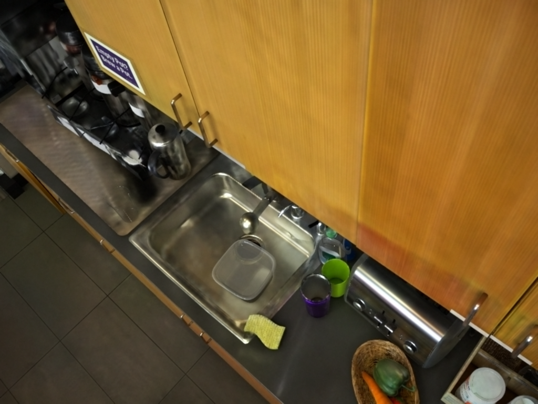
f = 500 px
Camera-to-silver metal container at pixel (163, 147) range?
Approximately 162 cm.
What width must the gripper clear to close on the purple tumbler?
Approximately 8 cm.
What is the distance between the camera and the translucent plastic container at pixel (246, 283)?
Approximately 159 cm.
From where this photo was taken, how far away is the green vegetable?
Approximately 127 cm.
